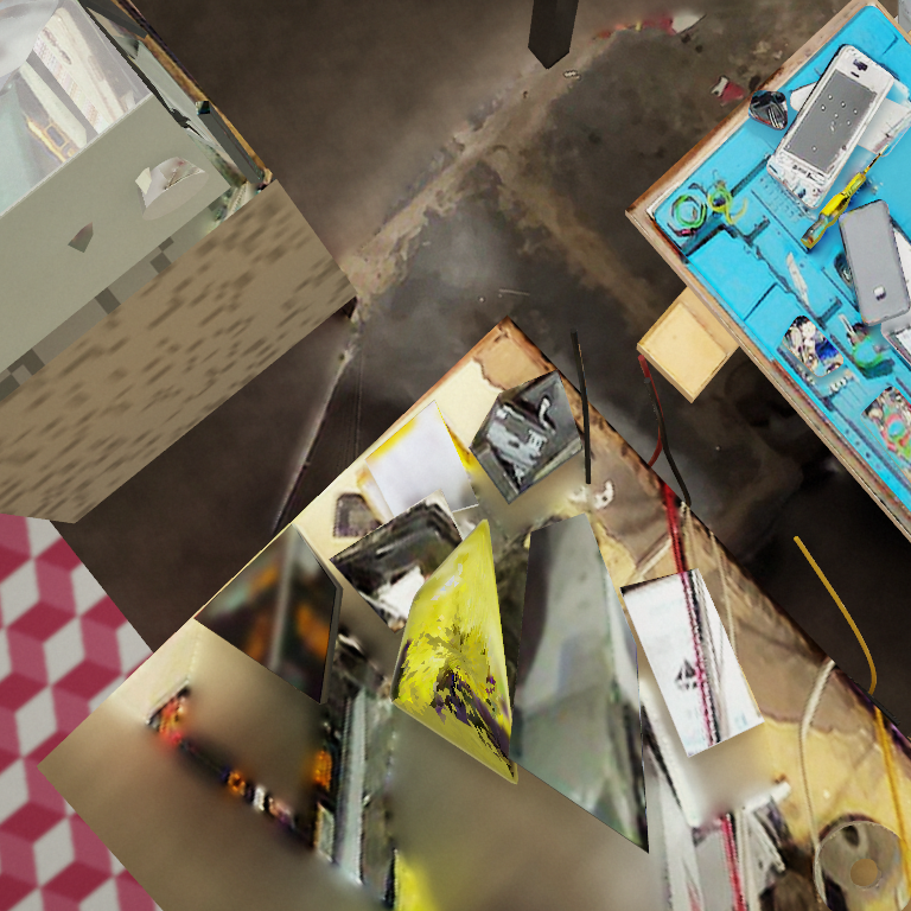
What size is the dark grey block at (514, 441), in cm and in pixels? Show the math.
True size: about 10.3 cm
Endpoints: (480, 466), (569, 403)
Size in the image = sqrt((569 - 480)^2 + (466 - 403)^2) = 109 px
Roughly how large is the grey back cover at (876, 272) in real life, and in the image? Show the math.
True size: about 11.5 cm
Endpoints: (860, 206), (889, 320)
Size in the image = sqrt((889 - 860)^2 + (320 - 206)^2) = 118 px
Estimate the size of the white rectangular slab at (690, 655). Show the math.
True size: about 16.1 cm
Endpoints: (657, 577), (726, 739)
Size in the image = sqrt((726 - 657)^2 + (739 - 577)^2) = 176 px
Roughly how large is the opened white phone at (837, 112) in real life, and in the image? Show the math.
True size: about 15.2 cm
Endpoints: (788, 191), (870, 59)
Size in the image = sqrt((870 - 788)^2 + (191 - 59)^2) = 155 px
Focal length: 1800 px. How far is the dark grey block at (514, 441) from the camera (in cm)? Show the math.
Depth = focal length * true size / size in the image = 1800 * 10.3 / 109 = 170.1 cm
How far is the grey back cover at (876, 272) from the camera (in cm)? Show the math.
Depth = focal length * true size / size in the image = 1800 * 11.5 / 118 = 175.4 cm
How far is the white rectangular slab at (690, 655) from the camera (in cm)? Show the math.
Depth = focal length * true size / size in the image = 1800 * 16.1 / 176 = 164.7 cm
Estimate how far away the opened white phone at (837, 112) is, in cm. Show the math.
Depth = focal length * true size / size in the image = 1800 * 15.2 / 155 = 176.5 cm
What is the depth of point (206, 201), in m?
1.77
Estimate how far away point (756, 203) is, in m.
1.77
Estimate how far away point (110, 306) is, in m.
1.78
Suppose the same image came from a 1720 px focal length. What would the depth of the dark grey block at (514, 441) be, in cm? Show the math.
Depth = focal length * true size / size in the image = 1720 * 10.3 / 109 = 162.5 cm
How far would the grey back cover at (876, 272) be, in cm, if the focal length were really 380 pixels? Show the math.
Depth = focal length * true size / size in the image = 380 * 11.5 / 118 = 37.0 cm
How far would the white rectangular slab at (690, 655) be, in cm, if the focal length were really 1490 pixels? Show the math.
Depth = focal length * true size / size in the image = 1490 * 16.1 / 176 = 136.3 cm
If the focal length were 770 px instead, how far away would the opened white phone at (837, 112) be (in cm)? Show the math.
Depth = focal length * true size / size in the image = 770 * 15.2 / 155 = 75.5 cm
